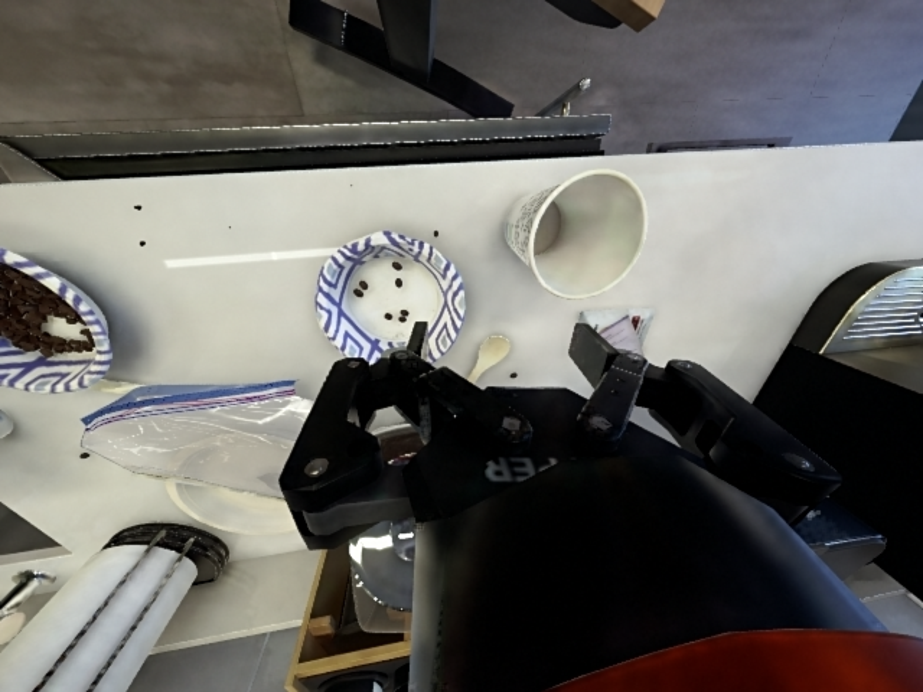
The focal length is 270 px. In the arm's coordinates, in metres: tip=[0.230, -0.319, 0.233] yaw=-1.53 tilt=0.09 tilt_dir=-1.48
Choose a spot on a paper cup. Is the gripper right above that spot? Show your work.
Paper cup: pixel (583, 251)
Spot straight below the gripper: (463, 272)
Offset right in the picture: about 0.105 m
Offset up in the picture: about 0.032 m
Picture right, in the arm's axes = (cos(yaw), sin(yaw)) = (cos(-1.53), sin(-1.53)) = (0.041, -0.999)
Picture up, in the arm's axes = (-sin(yaw), cos(yaw)) = (0.999, 0.041)
Move = offset right * picture right + offset up * picture up = 0.105 * (0.041, -0.999) + 0.032 * (0.999, 0.041) = (0.036, -0.104) m
New position = tip + move = (0.230, -0.319) + (0.036, -0.104) = (0.266, -0.423) m
Length of the move = sqrt(0.036^2 + (-0.104)^2) = 0.110 m
Lined up (within 0.02 m)? 0.110 >= 0.02, so no
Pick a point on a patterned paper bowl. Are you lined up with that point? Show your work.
Patterned paper bowl: pixel (352, 332)
Spot straight below the gripper: (463, 272)
Offset right in the picture: about -0.126 m
Offset up in the picture: about -0.063 m
Picture right, in the arm's axes = (cos(yaw), sin(yaw)) = (cos(-1.53), sin(-1.53)) = (0.041, -0.999)
Picture up, in the arm's axes = (-sin(yaw), cos(yaw)) = (0.999, 0.041)
Move = offset right * picture right + offset up * picture up = -0.126 * (0.041, -0.999) + (-0.063) * (0.999, 0.041) = (-0.068, 0.123) m
New position = tip + move = (0.230, -0.319) + (-0.068, 0.123) = (0.162, -0.196) m
Length of the move = sqrt((-0.068)^2 + 0.123^2) = 0.141 m
Lined up (within 0.02 m)? 0.141 >= 0.02, so no
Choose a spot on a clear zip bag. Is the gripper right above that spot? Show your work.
Clear zip bag: pixel (228, 424)
Spot straight below the gripper: (463, 272)
Offset right in the picture: about -0.260 m
Offset up in the picture: about -0.152 m
Picture right, in the arm's axes = (cos(yaw), sin(yaw)) = (cos(-1.53), sin(-1.53)) = (0.041, -0.999)
Picture up, in the arm's axes = (-sin(yaw), cos(yaw)) = (0.999, 0.041)
Move = offset right * picture right + offset up * picture up = -0.260 * (0.041, -0.999) + (-0.152) * (0.999, 0.041) = (-0.163, 0.254) m
New position = tip + move = (0.230, -0.319) + (-0.163, 0.254) = (0.067, -0.065) m
Length of the move = sqrt((-0.163)^2 + 0.254^2) = 0.302 m
Lined up (within 0.02 m)? 0.302 >= 0.02, so no
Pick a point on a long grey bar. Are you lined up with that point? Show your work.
Long grey bar: pixel (71, 147)
Spot straight below the gripper: (463, 272)
Offset right in the picture: about -0.369 m
Offset up in the picture: about 0.105 m
Picture right, in the arm's axes = (cos(yaw), sin(yaw)) = (cos(-1.53), sin(-1.53)) = (0.041, -0.999)
Picture up, in the arm's axes = (-sin(yaw), cos(yaw)) = (0.999, 0.041)
Move = offset right * picture right + offset up * picture up = -0.369 * (0.041, -0.999) + 0.105 * (0.999, 0.041) = (0.090, 0.373) m
New position = tip + move = (0.230, -0.319) + (0.090, 0.373) = (0.320, 0.054) m
Length of the move = sqrt(0.090^2 + 0.373^2) = 0.384 m
Lined up (within 0.02 m)? 0.384 >= 0.02, so no
